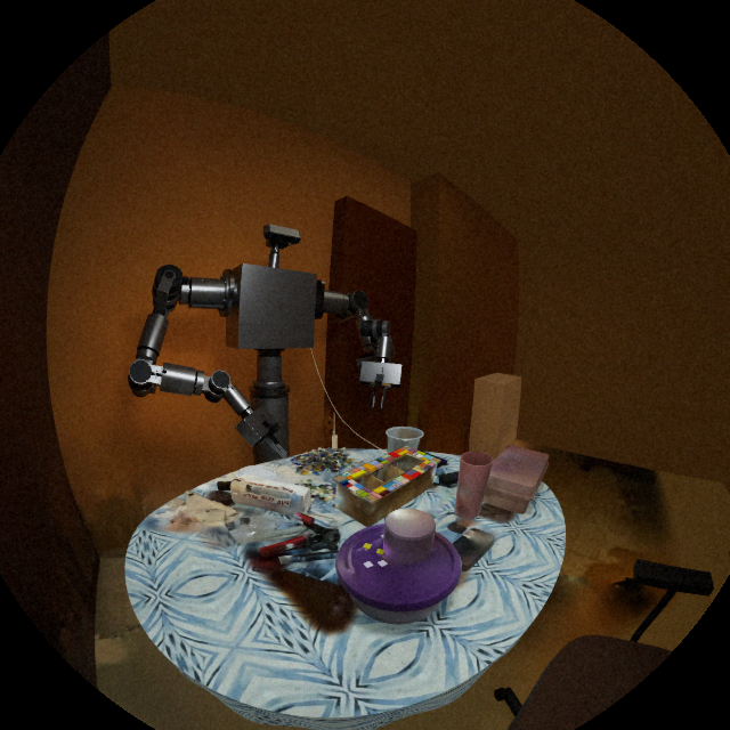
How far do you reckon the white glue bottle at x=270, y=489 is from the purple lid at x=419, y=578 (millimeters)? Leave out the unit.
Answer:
383
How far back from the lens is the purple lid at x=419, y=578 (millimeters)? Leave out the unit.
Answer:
343
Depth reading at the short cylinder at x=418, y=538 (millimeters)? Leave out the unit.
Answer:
371
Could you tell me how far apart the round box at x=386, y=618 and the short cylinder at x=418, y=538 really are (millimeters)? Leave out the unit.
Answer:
137
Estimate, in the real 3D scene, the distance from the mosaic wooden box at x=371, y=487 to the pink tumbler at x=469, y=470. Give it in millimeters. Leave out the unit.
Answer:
248
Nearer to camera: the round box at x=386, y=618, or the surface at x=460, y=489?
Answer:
round box at x=386, y=618
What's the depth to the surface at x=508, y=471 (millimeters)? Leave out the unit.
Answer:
659
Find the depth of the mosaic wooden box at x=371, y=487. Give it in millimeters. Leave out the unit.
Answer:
679
